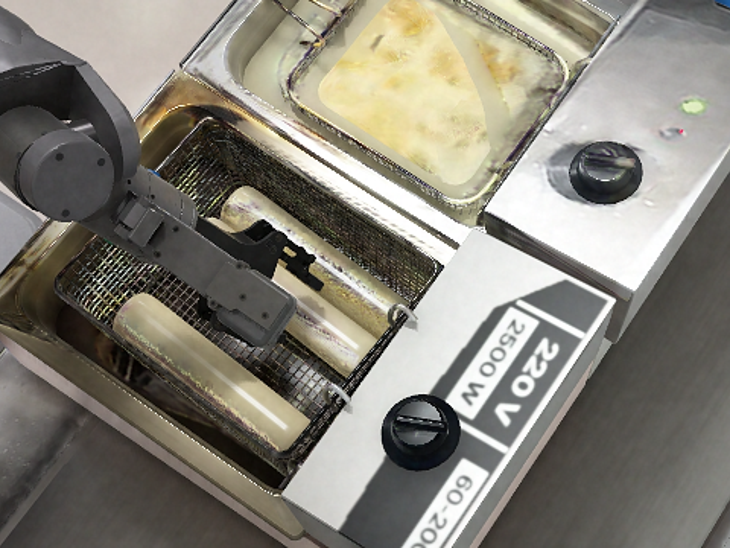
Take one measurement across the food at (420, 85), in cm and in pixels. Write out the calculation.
Real span ≈ 14.4 cm
Edges: (354, 42), (486, 128)
Span in pixels = √((486 − 354)² + (128 − 42)²) = 158 px
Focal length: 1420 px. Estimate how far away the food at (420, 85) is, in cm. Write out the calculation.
Depth = focal length × real span / span in pixels = 1420 × 14.4 / 158 = 129.4 cm
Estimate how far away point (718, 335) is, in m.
1.286
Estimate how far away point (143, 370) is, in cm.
118.8
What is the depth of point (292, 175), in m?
1.185
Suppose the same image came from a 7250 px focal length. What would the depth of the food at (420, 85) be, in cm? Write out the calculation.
Depth = focal length × real span / span in pixels = 7250 × 14.4 / 158 = 660.8 cm
